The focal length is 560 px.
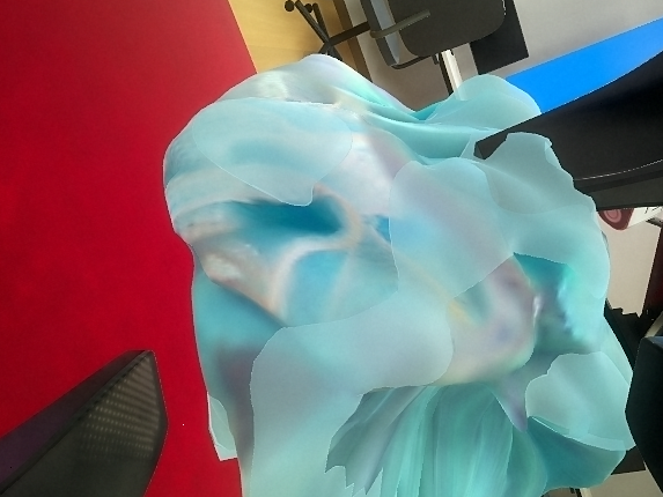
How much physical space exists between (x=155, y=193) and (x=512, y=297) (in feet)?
1.134

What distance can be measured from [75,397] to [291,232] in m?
0.053

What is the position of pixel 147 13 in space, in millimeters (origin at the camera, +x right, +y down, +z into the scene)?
(-151, -193, 469)

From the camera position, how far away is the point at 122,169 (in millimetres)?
383

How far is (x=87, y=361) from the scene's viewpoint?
1.018ft

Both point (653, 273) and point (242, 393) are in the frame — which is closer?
point (242, 393)

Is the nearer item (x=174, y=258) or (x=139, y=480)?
(x=139, y=480)

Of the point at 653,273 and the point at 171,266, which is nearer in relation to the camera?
the point at 653,273

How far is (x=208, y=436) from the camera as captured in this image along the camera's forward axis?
0.384 metres

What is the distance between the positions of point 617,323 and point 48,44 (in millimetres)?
355

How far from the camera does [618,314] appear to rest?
21.8cm

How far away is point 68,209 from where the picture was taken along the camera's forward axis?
330 millimetres

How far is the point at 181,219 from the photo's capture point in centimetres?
12.7

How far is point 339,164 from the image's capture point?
0.371 feet

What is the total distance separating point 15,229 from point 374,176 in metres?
0.250

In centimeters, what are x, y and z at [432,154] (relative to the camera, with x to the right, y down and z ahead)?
(2.6, -2.5, 14.6)

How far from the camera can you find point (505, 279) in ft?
0.350
